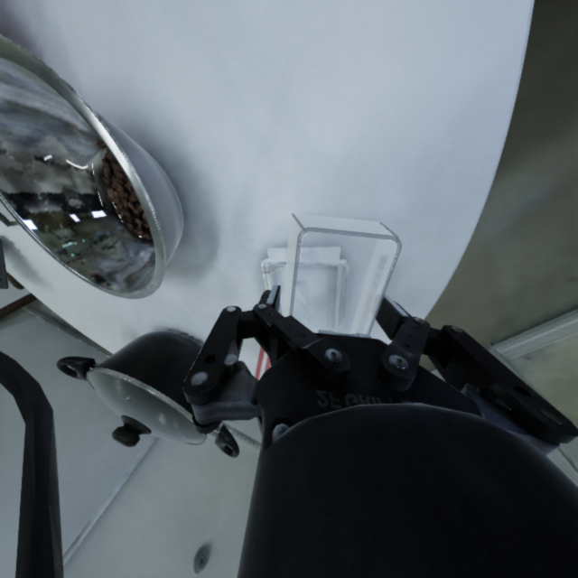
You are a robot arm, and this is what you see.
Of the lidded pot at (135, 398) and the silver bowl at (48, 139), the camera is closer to the silver bowl.
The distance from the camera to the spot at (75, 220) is 8 in.
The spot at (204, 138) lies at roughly 7 in from the camera.
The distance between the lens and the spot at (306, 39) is 5 in.
